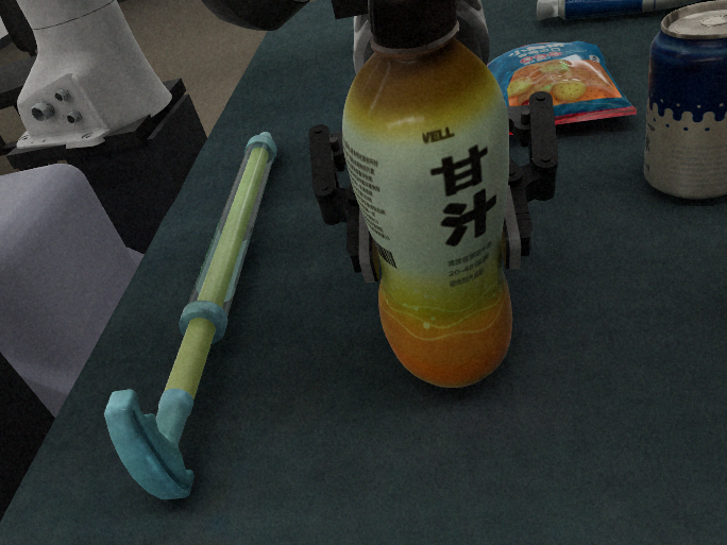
The drink bottle at pixel (436,238) is at a depth of 0.252 metres.
From the lens, the long toy at pixel (144,432) is about 0.289 metres away.
The spot at pixel (690,208) appears at a camera distance of 0.418 metres.
Looking through the camera, the spot at pixel (375,317) is about 0.404 metres away.
The z-distance from the camera to the spot at pixel (102,153) is 0.786 metres.
The camera is separated from the spot at pixel (406,235) by 0.254 metres.
From the camera's viewpoint, the farther of the spot at pixel (272,267) and the spot at pixel (214,439) is the spot at pixel (272,267).
